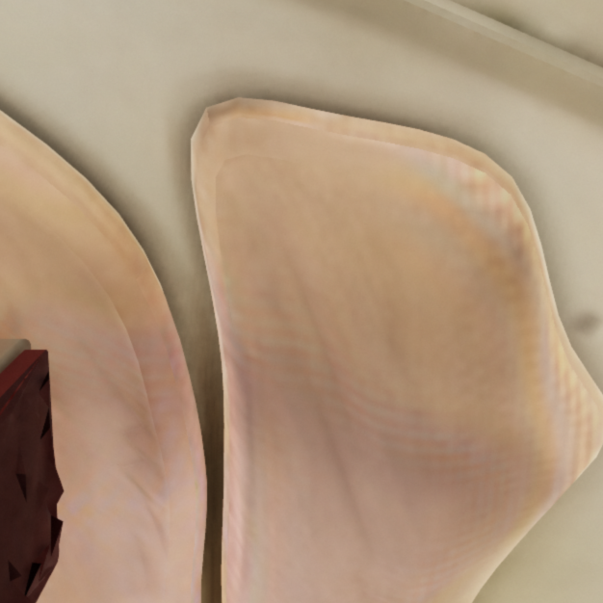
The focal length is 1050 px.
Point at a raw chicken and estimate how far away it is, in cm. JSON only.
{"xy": [365, 387], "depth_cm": 13.0}
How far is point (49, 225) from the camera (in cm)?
12.8
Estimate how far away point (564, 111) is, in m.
0.135
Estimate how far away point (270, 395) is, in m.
0.136
